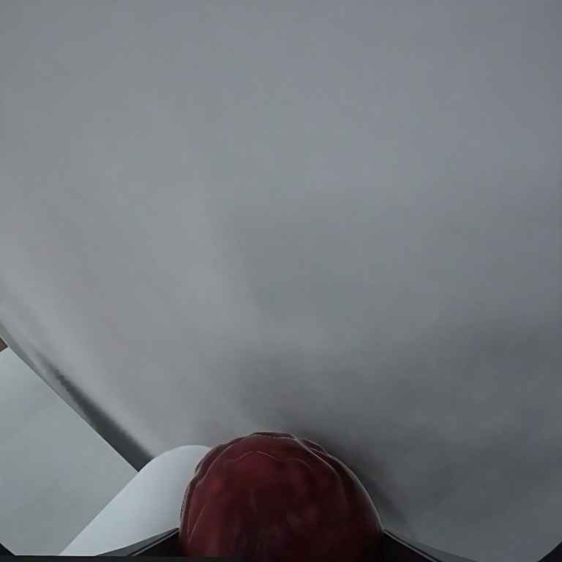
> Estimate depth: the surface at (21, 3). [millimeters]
105 mm
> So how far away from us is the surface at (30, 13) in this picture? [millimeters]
105 mm
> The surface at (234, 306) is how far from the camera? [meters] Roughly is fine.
0.13 m
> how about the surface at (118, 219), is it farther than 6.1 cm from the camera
yes
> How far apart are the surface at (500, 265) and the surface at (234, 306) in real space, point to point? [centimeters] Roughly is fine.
8 cm
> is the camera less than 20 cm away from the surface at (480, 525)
yes
